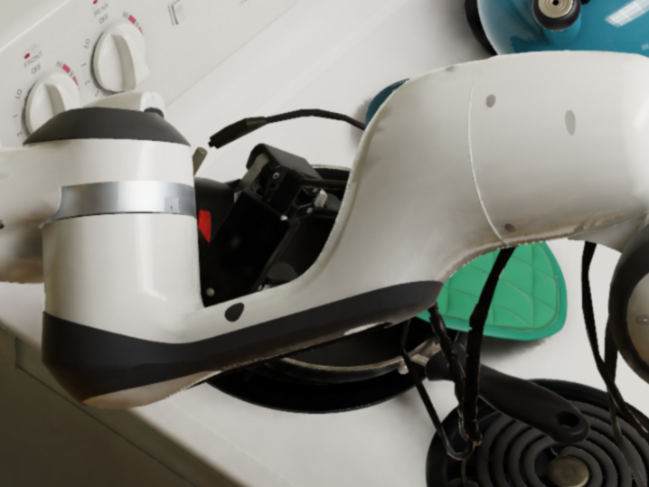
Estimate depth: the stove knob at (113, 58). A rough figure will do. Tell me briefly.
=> About 6 ft from the camera.
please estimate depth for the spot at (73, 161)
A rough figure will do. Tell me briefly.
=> I'd estimate 5 ft.
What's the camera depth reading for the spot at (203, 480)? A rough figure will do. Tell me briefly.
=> It's about 6 ft away.
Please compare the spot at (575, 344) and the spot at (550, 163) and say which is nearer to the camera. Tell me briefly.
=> The nearer one is the spot at (550, 163).
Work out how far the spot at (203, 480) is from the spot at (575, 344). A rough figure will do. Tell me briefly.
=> Somewhere around 1 ft.
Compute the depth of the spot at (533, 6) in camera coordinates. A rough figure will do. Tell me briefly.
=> Somewhere near 7 ft.
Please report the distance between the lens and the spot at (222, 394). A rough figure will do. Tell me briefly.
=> Approximately 6 ft.
